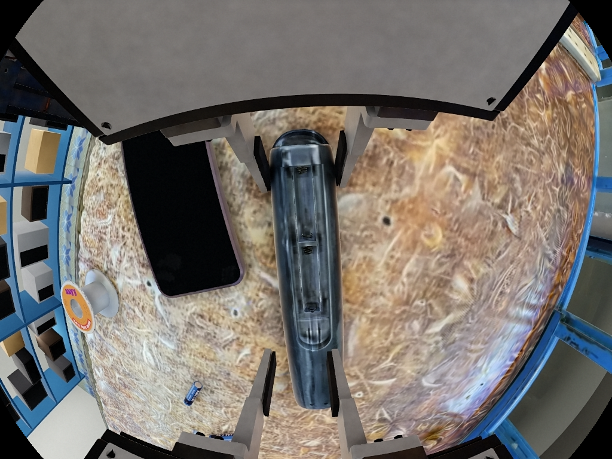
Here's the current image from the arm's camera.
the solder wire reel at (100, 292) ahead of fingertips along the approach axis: 29 mm
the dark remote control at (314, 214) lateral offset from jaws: 8 mm right
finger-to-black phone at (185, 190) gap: 137 mm
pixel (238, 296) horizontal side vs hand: Left
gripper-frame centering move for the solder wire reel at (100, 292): 194 mm left / 17 mm up
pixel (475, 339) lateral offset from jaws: 185 mm right
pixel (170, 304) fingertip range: 124 mm
